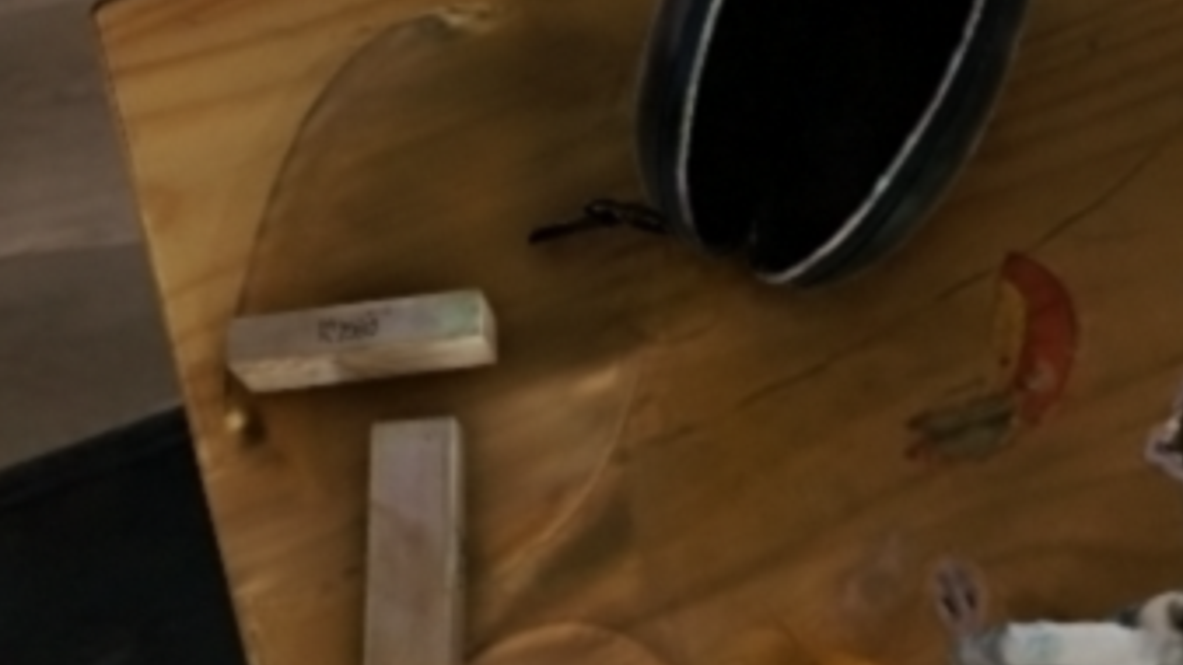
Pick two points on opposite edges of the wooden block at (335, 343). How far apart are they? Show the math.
Physical span ~ 7.8 cm
Endpoints: (228, 357), (496, 324)
Apparent span = sqrt((496 - 228)**2 + (357 - 324)**2) = 270 px
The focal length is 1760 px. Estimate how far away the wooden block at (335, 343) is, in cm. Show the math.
Distance from the camera = focal length * physical span / apparent span = 1760 * 7.8 / 270 = 50.8 cm
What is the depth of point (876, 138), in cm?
55.1
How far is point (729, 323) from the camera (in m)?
0.53
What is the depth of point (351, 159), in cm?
56.7
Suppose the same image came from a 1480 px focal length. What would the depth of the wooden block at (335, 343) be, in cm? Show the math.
Distance from the camera = focal length * physical span / apparent span = 1480 * 7.8 / 270 = 42.8 cm
